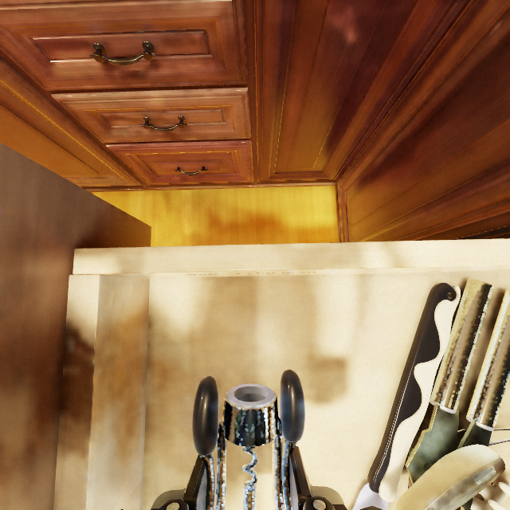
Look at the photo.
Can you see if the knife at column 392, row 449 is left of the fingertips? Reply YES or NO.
NO.

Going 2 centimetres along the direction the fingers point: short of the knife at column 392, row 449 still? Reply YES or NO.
YES.

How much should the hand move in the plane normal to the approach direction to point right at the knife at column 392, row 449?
Right by 10.3 centimetres, down by 1.9 centimetres.

